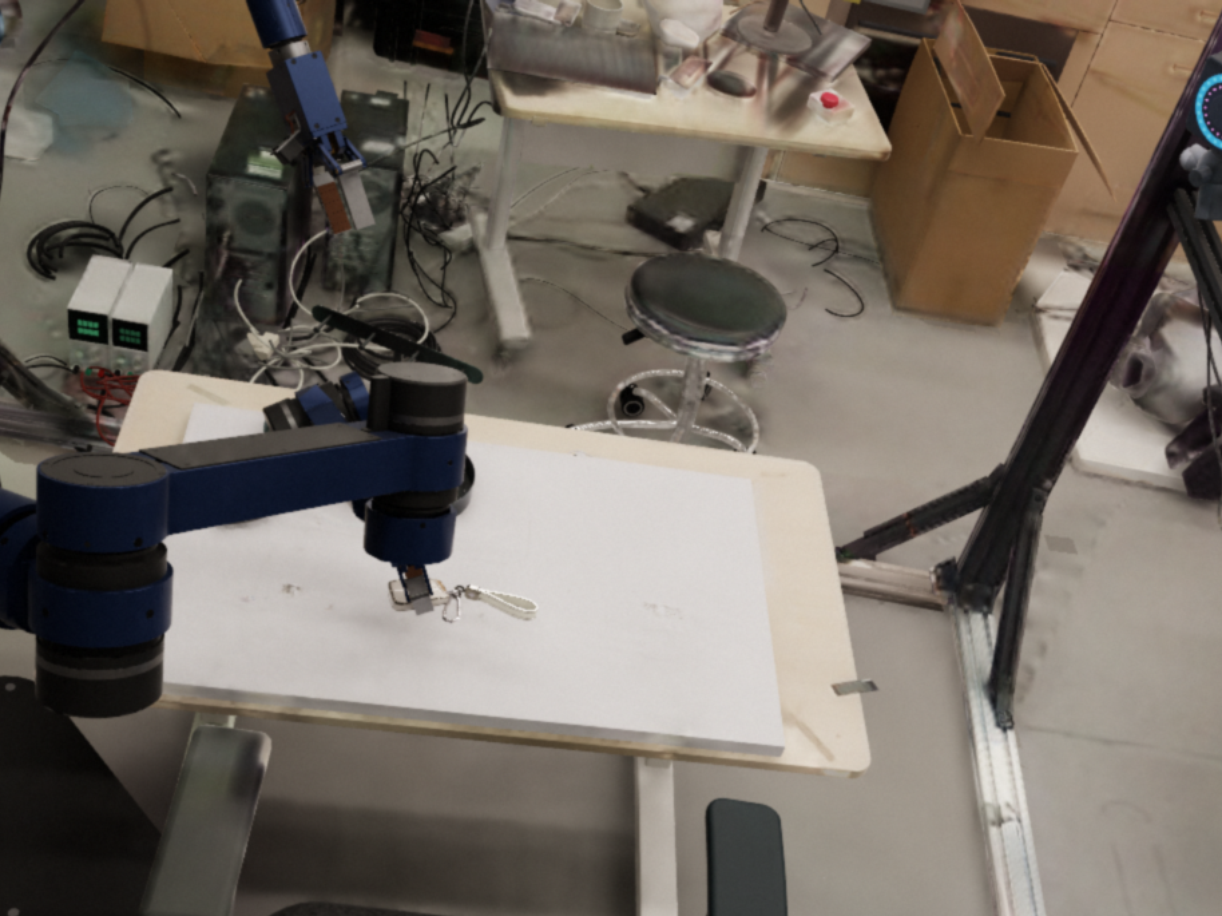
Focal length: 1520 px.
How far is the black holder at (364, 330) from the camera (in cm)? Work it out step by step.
True size ≈ 24.6 cm
Edges: (312, 316), (481, 381)
Apparent size = √((481 − 312)² + (381 − 316)²) = 181 px
Depth = focal length × true size / apparent size = 1520 × 24.6 / 181 = 206.6 cm
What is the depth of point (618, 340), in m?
3.55
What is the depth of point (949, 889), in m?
2.58
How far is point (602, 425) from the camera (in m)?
3.18
